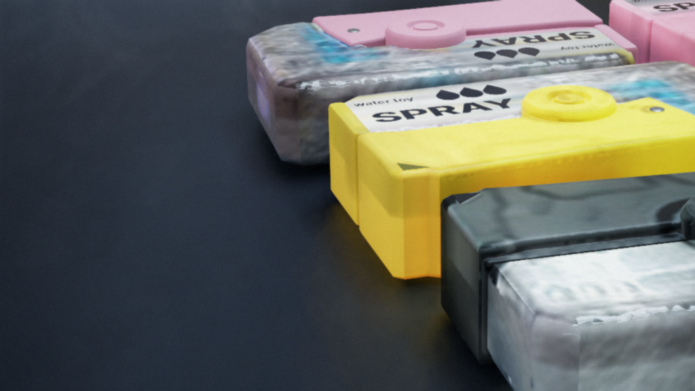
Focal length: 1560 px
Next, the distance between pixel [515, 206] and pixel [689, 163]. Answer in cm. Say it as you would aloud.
five centimetres
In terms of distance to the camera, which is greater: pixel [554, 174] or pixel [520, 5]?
pixel [520, 5]
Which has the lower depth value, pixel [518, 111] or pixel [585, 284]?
pixel [585, 284]
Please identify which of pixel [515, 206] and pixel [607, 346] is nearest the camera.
pixel [607, 346]
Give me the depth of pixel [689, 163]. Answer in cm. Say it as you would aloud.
thirty-two centimetres
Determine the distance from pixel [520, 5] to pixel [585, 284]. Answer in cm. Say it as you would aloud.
eighteen centimetres
